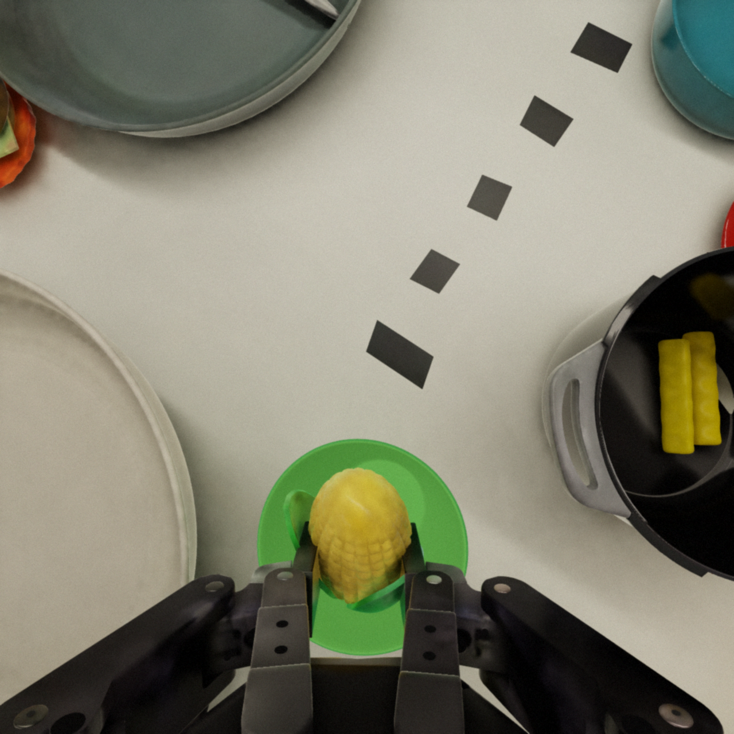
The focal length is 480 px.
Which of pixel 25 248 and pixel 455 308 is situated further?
pixel 25 248

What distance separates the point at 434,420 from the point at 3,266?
27.6 centimetres

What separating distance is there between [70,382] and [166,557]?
9.6 cm

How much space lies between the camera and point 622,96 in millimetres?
257

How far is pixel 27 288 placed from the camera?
0.202 meters

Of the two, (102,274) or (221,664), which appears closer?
(221,664)

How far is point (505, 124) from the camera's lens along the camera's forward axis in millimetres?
264

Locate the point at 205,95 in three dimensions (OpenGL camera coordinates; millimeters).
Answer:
(-94, 158, -281)

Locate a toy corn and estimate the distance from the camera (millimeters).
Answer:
(355, 559), 147 millimeters

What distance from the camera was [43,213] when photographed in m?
0.294

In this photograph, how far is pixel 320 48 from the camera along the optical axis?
241 millimetres

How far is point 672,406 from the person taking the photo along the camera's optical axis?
0.747 ft

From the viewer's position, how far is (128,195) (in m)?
0.288

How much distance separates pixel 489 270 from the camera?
0.258 metres

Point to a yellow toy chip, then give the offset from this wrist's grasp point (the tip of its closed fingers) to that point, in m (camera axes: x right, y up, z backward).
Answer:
[672, 432], offset (0.146, 0.038, -0.044)

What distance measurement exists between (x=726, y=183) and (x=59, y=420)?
35.5cm

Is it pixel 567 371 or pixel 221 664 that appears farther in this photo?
pixel 567 371

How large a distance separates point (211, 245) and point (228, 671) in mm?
220

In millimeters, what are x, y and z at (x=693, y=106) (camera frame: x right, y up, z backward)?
(163, 130, -241)
